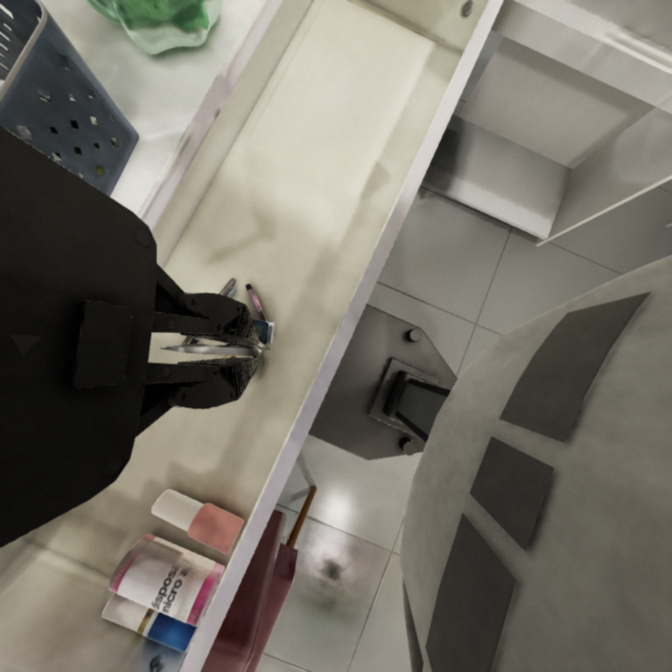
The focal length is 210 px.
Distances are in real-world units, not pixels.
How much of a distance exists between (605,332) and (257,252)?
346 mm

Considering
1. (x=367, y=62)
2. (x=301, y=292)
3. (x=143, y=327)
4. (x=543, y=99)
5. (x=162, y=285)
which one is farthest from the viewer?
(x=543, y=99)

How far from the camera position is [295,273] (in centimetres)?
32.0

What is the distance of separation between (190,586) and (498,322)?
150.3 cm

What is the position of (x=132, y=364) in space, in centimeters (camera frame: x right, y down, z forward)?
(-6.1, 0.9, 6.4)

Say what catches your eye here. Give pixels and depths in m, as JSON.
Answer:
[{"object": "pink capped bottle", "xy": [220, 521], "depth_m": 0.263}]

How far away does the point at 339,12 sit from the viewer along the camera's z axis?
35.9 centimetres

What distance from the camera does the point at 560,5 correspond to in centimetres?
57.5

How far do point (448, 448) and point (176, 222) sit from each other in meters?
0.40

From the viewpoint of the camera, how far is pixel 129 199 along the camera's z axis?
7.13 inches

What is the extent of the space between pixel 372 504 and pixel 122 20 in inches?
59.34

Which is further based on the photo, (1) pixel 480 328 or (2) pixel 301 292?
(1) pixel 480 328

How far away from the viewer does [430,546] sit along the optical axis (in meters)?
0.09

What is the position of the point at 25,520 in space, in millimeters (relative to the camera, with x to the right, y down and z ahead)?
(-64, 38, 44)

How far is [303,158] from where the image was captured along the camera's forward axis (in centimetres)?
33.5

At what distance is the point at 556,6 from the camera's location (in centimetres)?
57.4

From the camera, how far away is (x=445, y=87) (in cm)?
35.7

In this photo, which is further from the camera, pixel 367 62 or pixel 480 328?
pixel 480 328
